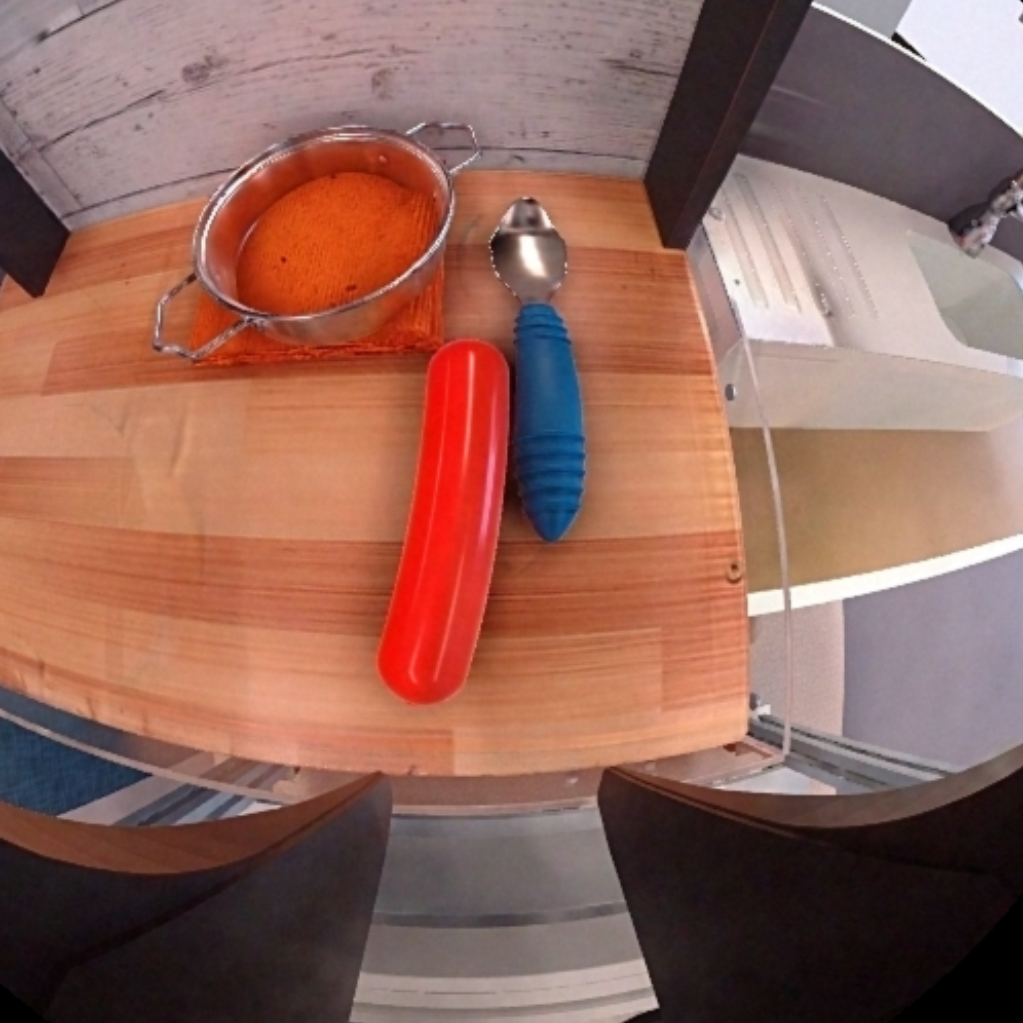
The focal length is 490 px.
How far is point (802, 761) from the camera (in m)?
0.371
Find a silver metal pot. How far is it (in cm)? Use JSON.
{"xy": [226, 208], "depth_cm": 16.2}
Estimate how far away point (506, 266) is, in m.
0.182
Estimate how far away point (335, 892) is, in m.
0.045
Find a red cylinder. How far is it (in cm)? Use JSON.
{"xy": [420, 621], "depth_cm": 12.2}
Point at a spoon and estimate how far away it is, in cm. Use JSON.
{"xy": [547, 481], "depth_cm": 14.7}
